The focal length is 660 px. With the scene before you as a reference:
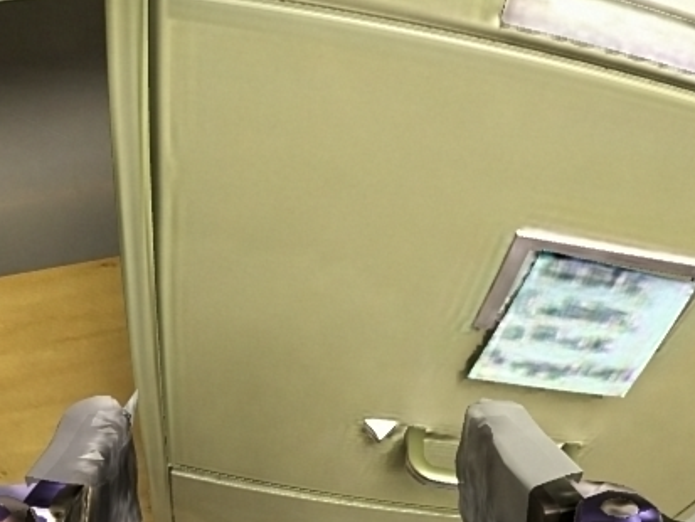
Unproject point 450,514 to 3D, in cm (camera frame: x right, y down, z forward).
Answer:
(6.9, 16.7, 41.5)

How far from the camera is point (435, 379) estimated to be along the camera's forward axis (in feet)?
0.977

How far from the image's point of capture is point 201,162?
21.8 cm

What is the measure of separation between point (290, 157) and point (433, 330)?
3.99 inches

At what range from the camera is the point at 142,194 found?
0.769ft

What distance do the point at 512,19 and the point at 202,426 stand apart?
0.266 metres

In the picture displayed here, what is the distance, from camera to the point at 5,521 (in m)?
0.069

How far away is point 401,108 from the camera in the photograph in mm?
198

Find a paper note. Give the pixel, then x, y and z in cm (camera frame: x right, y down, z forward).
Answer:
(606, 315), at (10.4, 2.4, 25.3)

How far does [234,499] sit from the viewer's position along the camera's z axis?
420 millimetres

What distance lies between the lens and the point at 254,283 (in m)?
0.260

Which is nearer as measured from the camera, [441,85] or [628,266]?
[441,85]

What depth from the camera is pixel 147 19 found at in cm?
18.4

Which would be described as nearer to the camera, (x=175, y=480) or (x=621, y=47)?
(x=621, y=47)

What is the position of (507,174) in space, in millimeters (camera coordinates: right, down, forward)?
(53, -28, 213)

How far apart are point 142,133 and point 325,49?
73 mm

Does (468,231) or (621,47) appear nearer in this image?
(621,47)

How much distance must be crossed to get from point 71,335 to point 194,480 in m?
0.628
